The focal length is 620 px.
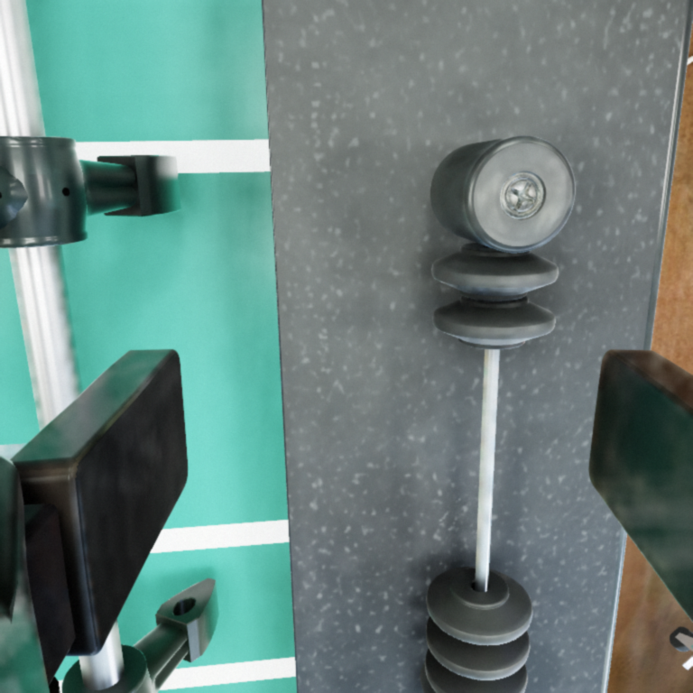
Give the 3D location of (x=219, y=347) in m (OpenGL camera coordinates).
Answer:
(-0.061, -0.001, -0.295)

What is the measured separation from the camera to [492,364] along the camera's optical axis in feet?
0.54

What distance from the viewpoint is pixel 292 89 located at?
0.524 ft

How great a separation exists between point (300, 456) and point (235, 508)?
0.15m

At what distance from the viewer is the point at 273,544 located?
32.9 centimetres

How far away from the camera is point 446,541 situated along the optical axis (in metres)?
0.20

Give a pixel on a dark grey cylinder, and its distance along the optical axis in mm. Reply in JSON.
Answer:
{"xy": [507, 190], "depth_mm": 140}

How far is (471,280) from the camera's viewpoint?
0.481ft

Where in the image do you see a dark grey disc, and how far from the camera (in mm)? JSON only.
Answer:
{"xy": [475, 314], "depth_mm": 153}

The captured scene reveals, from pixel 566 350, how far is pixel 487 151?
0.253 ft

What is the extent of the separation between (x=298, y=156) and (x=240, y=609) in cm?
26.5

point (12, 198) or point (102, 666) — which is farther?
point (102, 666)

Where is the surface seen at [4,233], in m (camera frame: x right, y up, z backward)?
(-0.103, 0.034, -0.185)

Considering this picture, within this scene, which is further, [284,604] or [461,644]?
[284,604]

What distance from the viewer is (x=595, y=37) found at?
0.16 meters

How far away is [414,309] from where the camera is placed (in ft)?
0.59

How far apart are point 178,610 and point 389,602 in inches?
5.46

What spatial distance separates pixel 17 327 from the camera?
0.28 meters

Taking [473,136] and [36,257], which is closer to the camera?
[473,136]
